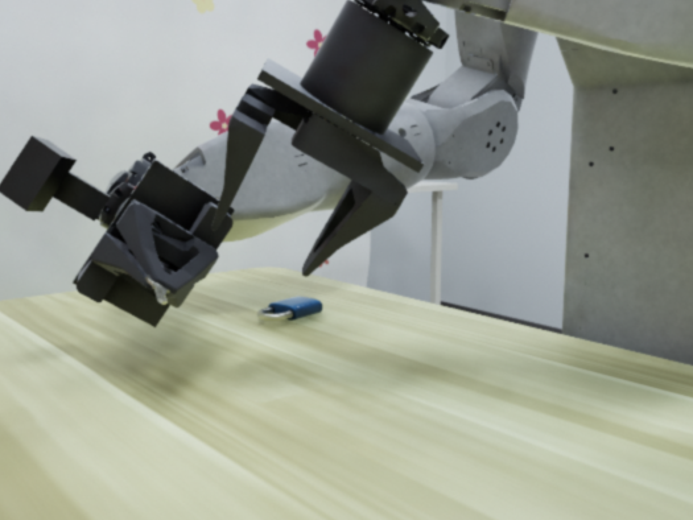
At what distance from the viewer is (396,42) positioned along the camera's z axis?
370mm

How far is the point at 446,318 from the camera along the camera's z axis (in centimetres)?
62.6

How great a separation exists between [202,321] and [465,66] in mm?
463

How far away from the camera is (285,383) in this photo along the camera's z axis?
45.7 centimetres

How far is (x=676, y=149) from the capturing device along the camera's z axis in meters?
0.526

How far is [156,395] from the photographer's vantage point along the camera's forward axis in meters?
0.434

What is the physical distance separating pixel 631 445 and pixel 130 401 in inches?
11.13

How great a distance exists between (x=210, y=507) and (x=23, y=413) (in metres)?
0.164

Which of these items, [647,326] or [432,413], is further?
[647,326]

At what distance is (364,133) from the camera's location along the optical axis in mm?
382

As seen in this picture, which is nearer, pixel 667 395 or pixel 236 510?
pixel 236 510

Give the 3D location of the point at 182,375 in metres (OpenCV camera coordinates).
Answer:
(-0.110, 0.077, 0.471)

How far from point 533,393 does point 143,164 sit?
1.170 ft

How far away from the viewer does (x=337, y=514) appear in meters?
0.297

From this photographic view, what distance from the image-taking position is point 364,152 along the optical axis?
39.0 centimetres

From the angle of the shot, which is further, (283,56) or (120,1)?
(283,56)

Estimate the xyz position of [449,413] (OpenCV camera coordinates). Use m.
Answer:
(0.059, 0.088, 0.407)
